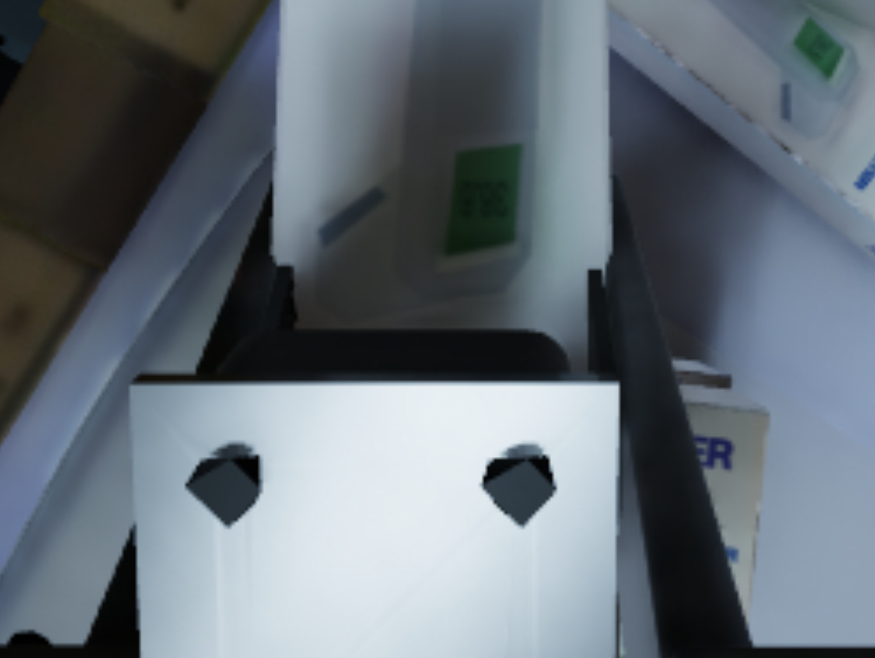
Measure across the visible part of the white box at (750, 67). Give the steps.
Real size ≈ 4.7 cm
Endpoints: (707, 123), (804, 1)
Size in pixels = sqrt((804 - 707)^2 + (123 - 1)^2) = 156 px
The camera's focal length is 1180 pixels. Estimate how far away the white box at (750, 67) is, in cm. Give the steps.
Distance from the camera = focal length * real size / size in pixels = 1180 * 4.7 / 156 = 35.6 cm
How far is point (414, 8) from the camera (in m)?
0.162
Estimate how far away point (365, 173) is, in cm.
15.8
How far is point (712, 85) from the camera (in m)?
0.325
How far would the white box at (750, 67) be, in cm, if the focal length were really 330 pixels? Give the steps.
Distance from the camera = focal length * real size / size in pixels = 330 * 4.7 / 156 = 9.9 cm
